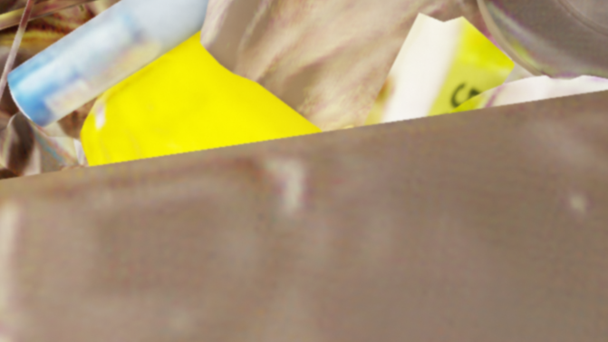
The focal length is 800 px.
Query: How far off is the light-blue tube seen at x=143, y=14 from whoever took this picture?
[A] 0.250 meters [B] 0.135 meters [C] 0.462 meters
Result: C
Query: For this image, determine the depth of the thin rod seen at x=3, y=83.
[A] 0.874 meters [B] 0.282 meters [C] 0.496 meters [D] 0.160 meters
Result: C
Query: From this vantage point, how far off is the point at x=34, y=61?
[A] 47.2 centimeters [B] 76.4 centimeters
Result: A
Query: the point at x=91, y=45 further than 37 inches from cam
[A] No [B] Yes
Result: A
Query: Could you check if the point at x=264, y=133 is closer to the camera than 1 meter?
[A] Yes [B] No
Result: A
